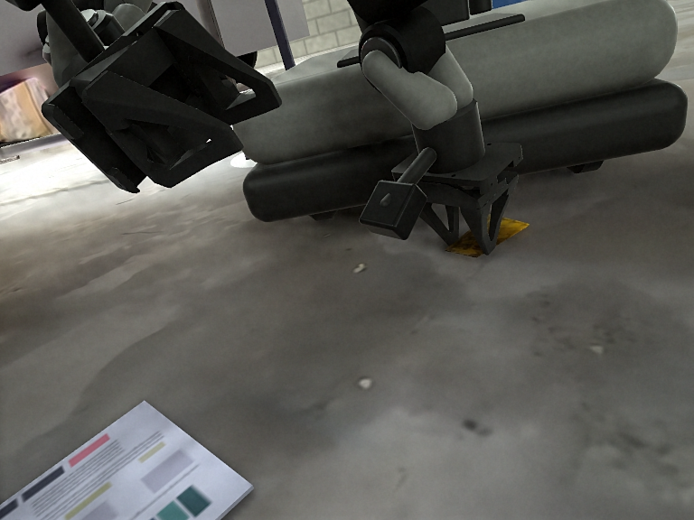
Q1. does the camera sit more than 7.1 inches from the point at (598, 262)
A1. yes

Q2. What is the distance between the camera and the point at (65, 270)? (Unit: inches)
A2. 27.4 inches

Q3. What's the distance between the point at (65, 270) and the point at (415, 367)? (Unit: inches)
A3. 24.5 inches

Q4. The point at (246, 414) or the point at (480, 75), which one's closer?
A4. the point at (246, 414)

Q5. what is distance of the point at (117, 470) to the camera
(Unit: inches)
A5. 11.9 inches

